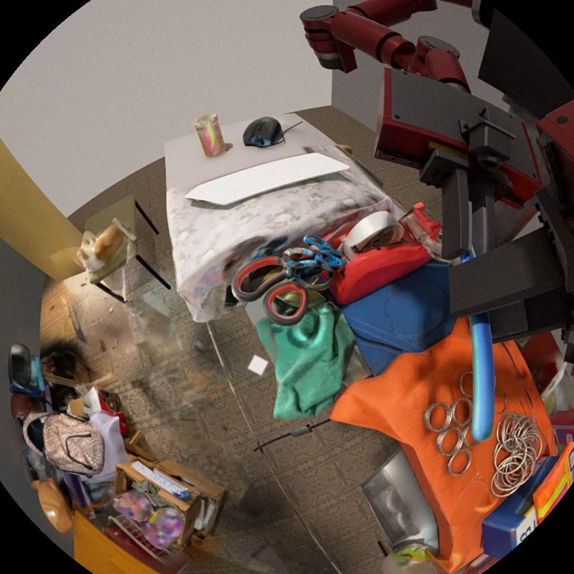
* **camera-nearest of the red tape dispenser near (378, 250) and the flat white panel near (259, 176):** The red tape dispenser
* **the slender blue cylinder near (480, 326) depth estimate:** 9.6 cm
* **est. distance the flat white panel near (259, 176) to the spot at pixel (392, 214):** 23.4 cm
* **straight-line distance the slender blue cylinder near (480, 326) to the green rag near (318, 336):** 20.3 cm
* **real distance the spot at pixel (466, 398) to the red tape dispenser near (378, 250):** 21.9 cm
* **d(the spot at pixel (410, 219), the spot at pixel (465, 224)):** 22.1 cm
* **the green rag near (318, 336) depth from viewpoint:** 28.5 cm
